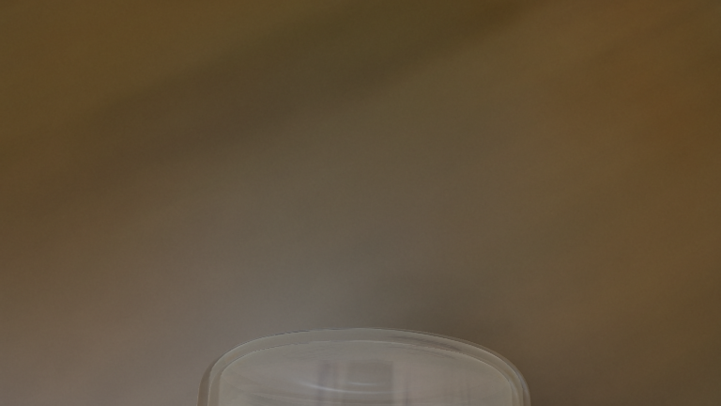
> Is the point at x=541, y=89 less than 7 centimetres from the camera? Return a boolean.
false
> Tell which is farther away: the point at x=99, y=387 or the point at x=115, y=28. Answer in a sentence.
The point at x=115, y=28 sits farther back.
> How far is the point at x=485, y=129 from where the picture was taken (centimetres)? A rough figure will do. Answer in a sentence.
I'd say 14 centimetres.
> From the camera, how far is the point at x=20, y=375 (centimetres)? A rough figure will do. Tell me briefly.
About 13 centimetres from the camera.
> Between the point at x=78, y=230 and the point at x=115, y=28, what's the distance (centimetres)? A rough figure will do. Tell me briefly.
4 centimetres or so.
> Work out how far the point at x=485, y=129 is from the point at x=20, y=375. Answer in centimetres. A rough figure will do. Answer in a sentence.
They're about 9 centimetres apart.
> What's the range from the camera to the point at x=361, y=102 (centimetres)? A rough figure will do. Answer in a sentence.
I'd estimate 14 centimetres.
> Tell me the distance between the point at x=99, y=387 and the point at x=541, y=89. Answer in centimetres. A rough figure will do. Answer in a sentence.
It comes to 9 centimetres.
